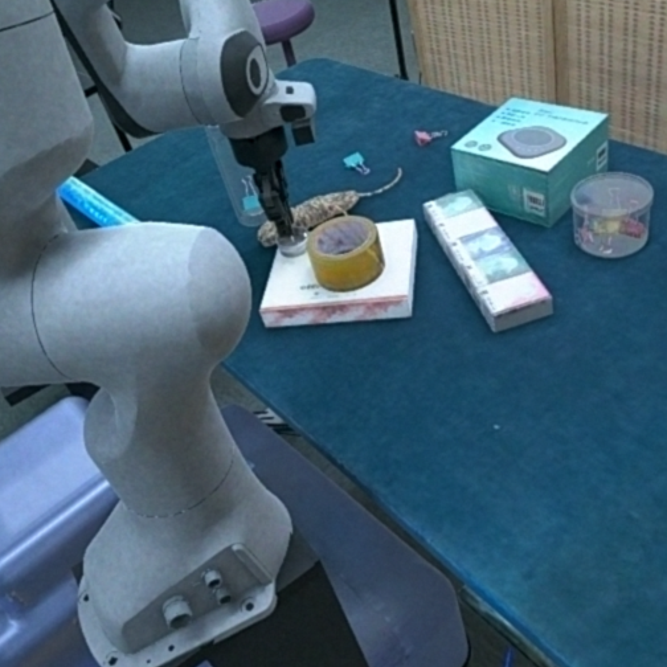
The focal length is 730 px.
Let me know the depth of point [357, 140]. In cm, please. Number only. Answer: 134.7
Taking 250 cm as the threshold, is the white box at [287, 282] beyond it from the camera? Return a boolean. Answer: False
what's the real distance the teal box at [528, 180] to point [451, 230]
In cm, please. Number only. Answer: 12.6
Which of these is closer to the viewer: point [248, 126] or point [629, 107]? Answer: point [248, 126]
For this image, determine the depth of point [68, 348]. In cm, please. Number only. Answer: 49.1
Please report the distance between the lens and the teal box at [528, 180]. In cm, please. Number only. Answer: 100.5
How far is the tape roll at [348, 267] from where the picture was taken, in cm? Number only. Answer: 95.5
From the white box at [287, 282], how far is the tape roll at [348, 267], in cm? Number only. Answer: 11.3
